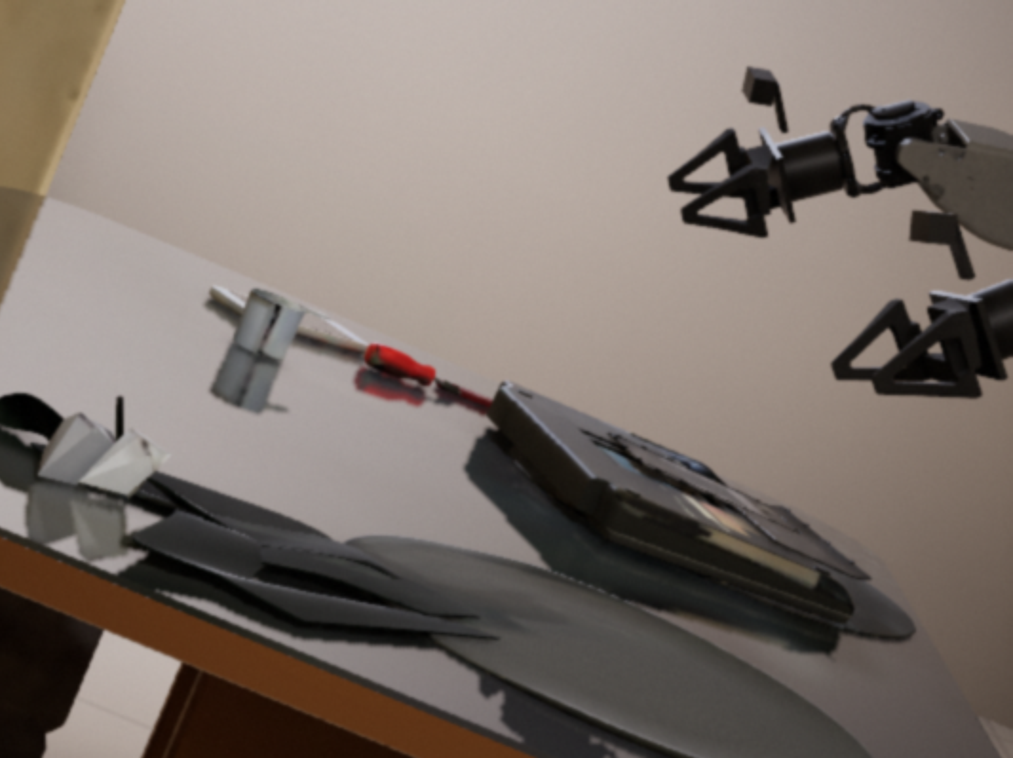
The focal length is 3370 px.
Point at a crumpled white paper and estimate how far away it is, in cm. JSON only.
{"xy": [103, 468], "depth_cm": 208.2}
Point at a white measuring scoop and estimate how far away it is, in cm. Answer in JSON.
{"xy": [265, 337], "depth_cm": 279.3}
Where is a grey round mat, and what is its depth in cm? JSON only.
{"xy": [886, 616], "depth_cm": 282.3}
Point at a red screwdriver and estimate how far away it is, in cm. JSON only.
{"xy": [405, 367], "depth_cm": 297.1}
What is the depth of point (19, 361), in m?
2.381
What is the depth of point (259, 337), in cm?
279.3
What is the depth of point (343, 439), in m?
2.599
